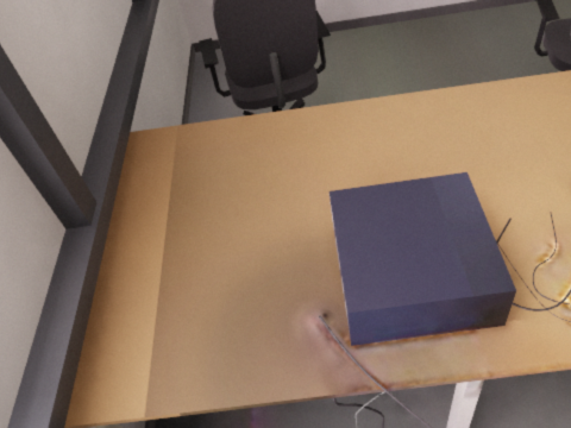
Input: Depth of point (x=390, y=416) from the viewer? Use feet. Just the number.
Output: 6.6
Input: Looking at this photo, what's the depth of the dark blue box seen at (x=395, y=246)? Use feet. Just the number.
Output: 4.6
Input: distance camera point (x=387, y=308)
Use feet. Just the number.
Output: 4.2
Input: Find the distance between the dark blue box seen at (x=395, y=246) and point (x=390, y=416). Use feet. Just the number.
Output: 3.0
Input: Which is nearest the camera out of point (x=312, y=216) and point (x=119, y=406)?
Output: point (x=119, y=406)
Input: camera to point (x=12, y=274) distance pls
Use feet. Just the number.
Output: 4.4
